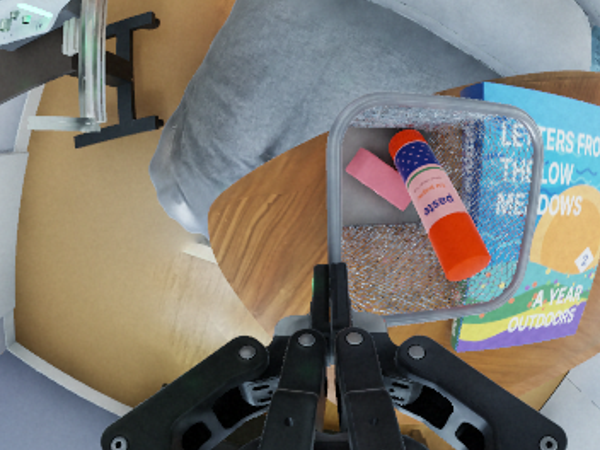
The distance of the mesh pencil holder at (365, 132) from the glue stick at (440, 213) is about 9.0 centimeters.
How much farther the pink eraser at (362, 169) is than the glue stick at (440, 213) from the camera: 5.7 centimeters.
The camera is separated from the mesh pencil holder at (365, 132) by 22.5 centimeters.
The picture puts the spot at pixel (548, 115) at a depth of 18.8 centimeters.
